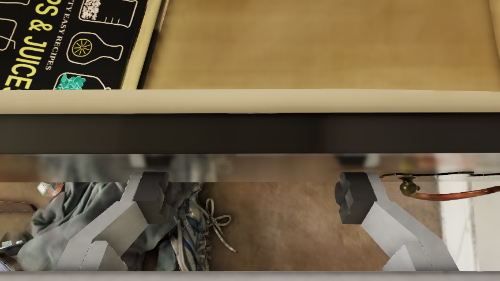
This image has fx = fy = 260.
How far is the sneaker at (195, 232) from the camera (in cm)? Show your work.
Actual size ≈ 16.0 cm
Edges: (170, 241), (231, 221)
Size in pixels = √((231 − 170)² + (241 − 221)²) = 64 px
Distance = focal length × actual size ÷ size in pixels = 260 × 16.0 ÷ 64 = 65.0 cm
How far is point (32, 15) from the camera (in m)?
0.203
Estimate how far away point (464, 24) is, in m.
0.231
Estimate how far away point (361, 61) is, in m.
0.226
